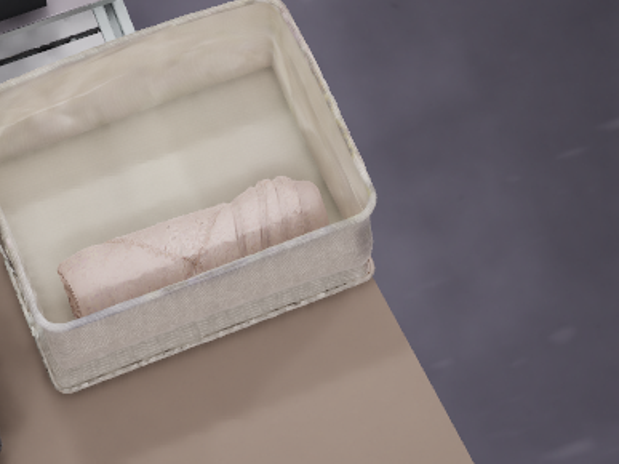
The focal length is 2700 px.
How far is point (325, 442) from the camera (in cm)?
217.6
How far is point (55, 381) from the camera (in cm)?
220.2
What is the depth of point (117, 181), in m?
2.27
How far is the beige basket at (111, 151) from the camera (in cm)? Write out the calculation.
True size ≈ 29.6 cm
Edges: (0, 251), (343, 121)
Size in pixels = √((343 − 0)² + (251 − 121)²) = 367 px
Depth = focal length × true size / size in pixels = 2700 × 29.6 / 367 = 217.8 cm
